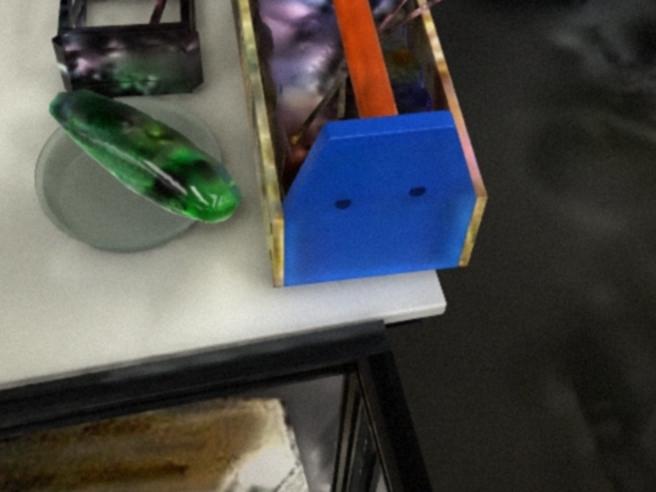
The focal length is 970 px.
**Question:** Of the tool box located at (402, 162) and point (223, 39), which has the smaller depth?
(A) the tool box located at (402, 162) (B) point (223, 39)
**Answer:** (A) the tool box located at (402, 162)

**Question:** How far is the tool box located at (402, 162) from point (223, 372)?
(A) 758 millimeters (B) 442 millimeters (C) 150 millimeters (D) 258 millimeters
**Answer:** (C) 150 millimeters

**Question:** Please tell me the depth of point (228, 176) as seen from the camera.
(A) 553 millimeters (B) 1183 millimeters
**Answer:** (A) 553 millimeters

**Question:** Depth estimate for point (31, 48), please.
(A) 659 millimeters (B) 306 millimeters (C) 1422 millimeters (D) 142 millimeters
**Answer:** (A) 659 millimeters

